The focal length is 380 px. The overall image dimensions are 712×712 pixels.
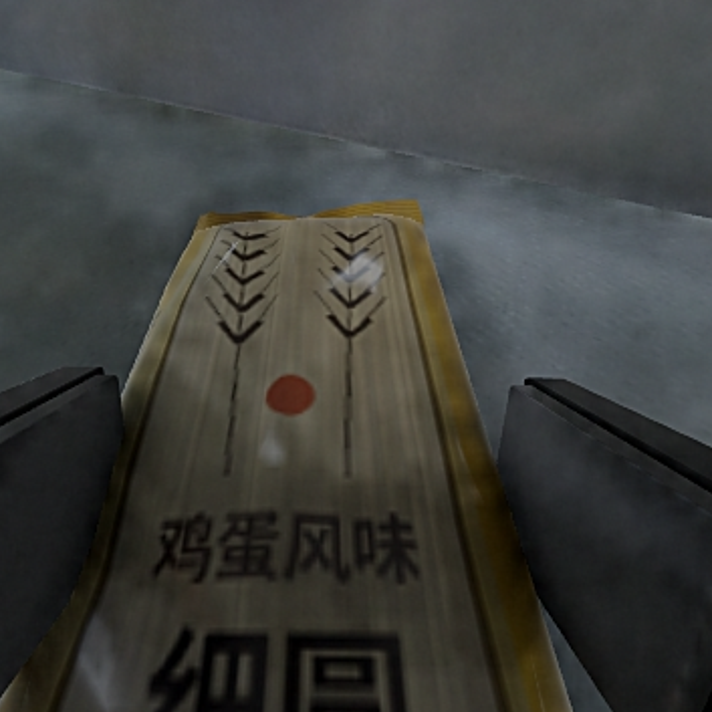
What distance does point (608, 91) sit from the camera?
230 millimetres

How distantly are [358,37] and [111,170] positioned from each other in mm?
180

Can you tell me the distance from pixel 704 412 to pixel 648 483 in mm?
132

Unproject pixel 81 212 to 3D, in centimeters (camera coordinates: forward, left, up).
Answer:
(19.5, 15.5, 7.8)

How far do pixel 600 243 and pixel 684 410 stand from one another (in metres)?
0.11

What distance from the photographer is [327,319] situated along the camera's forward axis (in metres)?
0.08

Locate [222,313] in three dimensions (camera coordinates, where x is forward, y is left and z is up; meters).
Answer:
(0.081, 0.031, 0.009)

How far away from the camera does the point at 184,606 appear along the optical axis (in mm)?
47

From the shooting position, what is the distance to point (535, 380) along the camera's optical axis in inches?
2.64

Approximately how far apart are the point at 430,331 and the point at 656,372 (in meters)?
0.12

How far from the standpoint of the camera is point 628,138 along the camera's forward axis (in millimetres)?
239

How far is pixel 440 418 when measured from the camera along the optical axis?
0.07 meters

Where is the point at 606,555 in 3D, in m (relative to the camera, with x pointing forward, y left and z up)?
(0.046, -0.026, -0.022)

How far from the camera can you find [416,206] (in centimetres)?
14.7

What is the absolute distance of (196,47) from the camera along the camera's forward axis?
0.29 m

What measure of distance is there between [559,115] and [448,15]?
8.6cm

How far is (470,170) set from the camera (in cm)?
27.5
